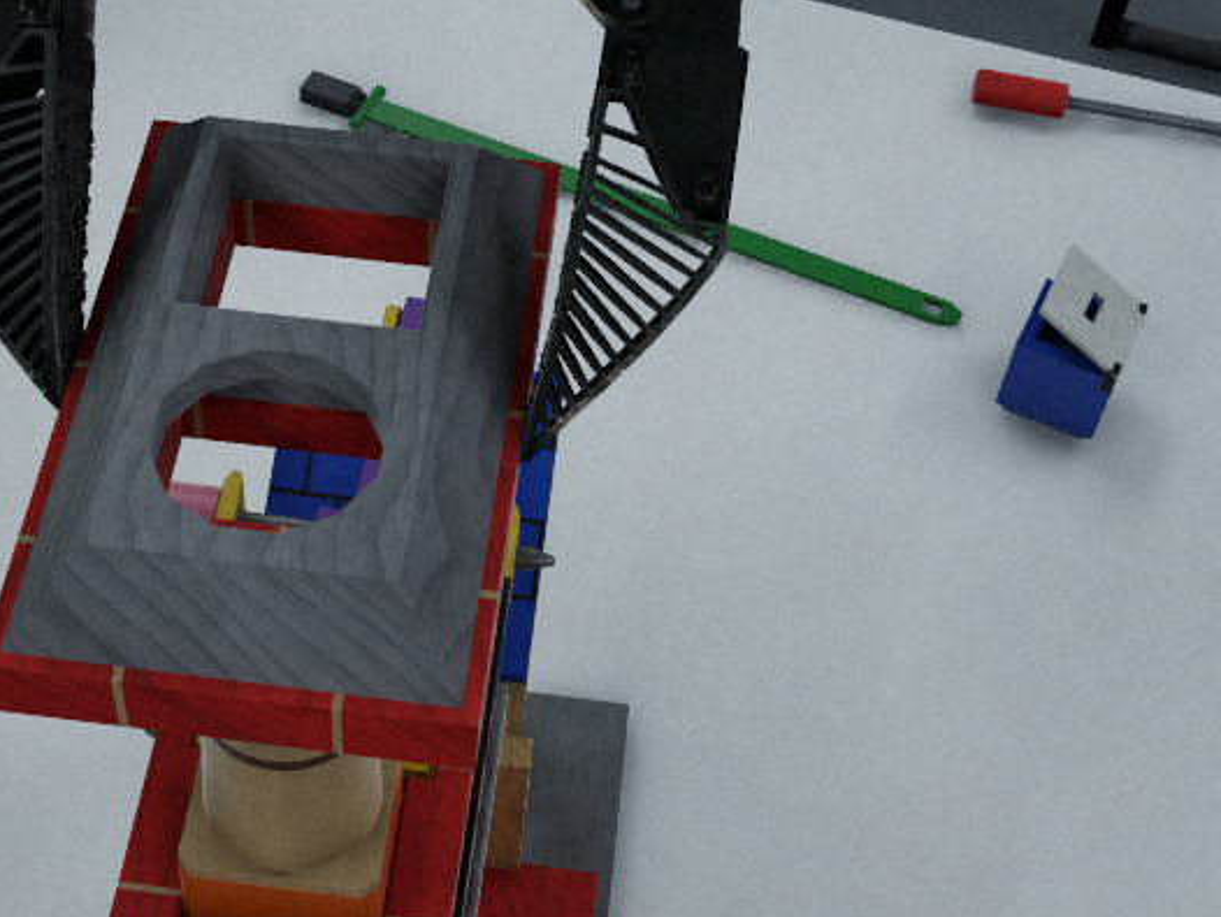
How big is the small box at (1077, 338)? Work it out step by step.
Physical span: about 6.7 cm
Opposite edges: (1040, 422), (1107, 271)
Apparent span = sqrt((1107 - 1040)^2 + (422 - 271)^2) = 165 px
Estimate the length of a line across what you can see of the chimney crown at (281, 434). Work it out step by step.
Physical span: about 8.2 cm
Opposite edges: (63, 402), (519, 469)
Apparent span = sqrt((519 - 63)^2 + (469 - 402)^2) = 461 px
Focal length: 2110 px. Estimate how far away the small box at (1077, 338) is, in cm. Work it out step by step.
Distance = focal length * physical span / apparent span = 2110 * 6.7 / 165 = 85.7 cm
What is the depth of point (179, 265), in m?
0.375
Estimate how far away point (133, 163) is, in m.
0.960
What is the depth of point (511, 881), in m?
0.635
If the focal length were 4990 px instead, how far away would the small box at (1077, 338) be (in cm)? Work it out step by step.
Distance = focal length * physical span / apparent span = 4990 * 6.7 / 165 = 202.6 cm
